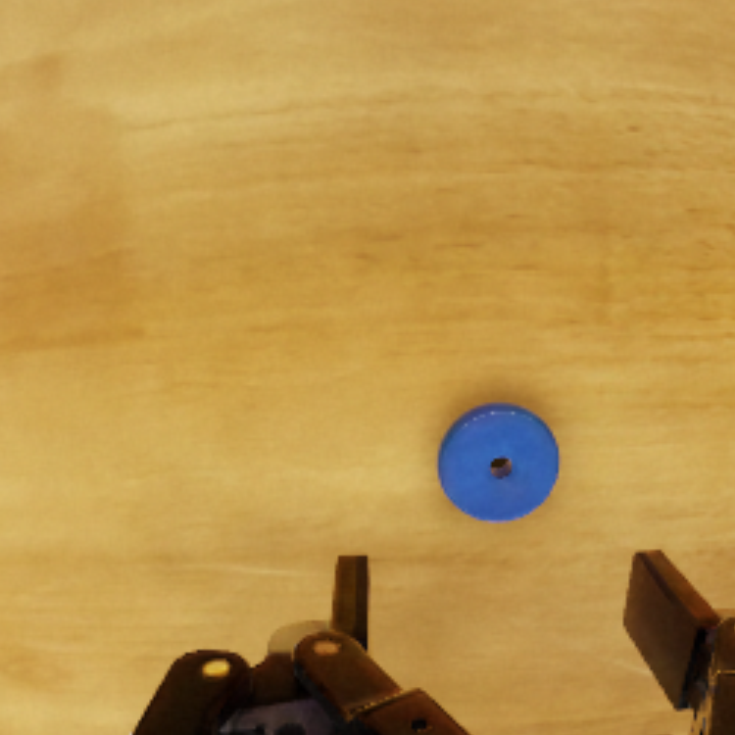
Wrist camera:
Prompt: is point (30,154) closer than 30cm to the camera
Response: yes

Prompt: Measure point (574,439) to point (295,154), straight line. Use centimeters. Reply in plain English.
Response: Close to 12.4cm.

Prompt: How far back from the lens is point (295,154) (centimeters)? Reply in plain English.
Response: Estimated at 20.5cm.

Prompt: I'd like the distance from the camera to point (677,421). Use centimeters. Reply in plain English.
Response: It's roughly 21.9cm from the lens.

